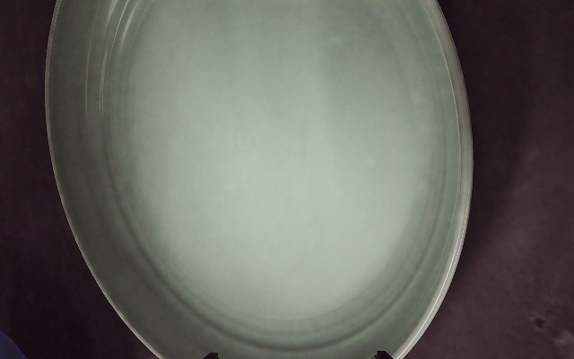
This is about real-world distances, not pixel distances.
> How far is it from the spot at pixel (305, 72) over to the spot at pixel (294, 209)?
Roughly 5.2 centimeters in a straight line.
> What is the depth value of the spot at pixel (500, 205)?
Approximately 18.1 centimeters.
> In terms of distance to the camera, which is greater: the spot at pixel (221, 58) or the spot at pixel (506, 203)?
The spot at pixel (221, 58) is further away.
> How far is the spot at pixel (428, 345) from where the picture was taken?
20.5 centimeters, roughly.
> Range to the spot at pixel (305, 72)?
That's 20.8 centimeters.
